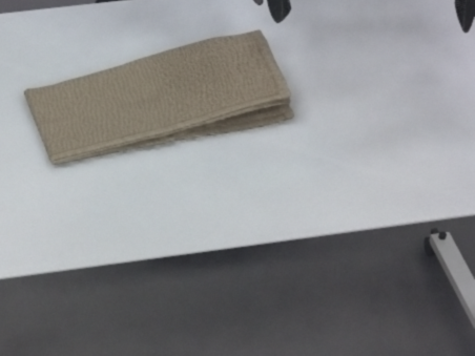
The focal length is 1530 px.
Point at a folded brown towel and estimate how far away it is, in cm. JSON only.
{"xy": [66, 126], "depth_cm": 236.0}
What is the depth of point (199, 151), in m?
2.347
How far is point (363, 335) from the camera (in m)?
3.105
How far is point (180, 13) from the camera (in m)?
2.591
